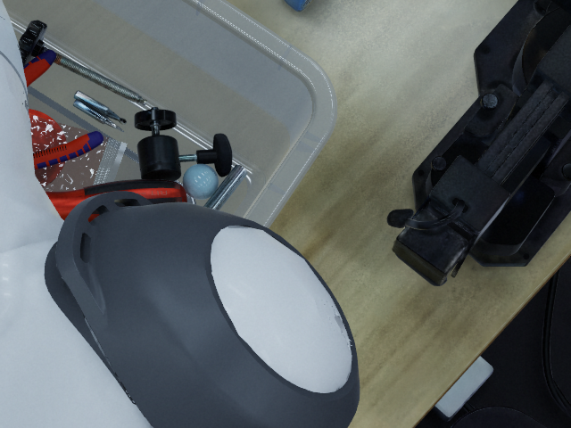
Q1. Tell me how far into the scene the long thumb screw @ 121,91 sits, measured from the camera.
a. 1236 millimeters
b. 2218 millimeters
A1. a

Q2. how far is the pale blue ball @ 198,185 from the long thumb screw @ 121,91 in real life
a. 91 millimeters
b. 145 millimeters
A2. a

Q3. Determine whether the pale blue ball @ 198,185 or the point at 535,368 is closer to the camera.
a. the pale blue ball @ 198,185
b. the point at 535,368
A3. a

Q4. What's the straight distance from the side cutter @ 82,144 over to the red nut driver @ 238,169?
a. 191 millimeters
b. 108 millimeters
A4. b

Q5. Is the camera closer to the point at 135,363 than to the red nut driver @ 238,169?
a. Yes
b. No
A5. a

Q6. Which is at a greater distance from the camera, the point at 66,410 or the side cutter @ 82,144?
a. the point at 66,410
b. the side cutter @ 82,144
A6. b

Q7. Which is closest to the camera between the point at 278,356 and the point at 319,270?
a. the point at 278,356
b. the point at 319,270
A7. a

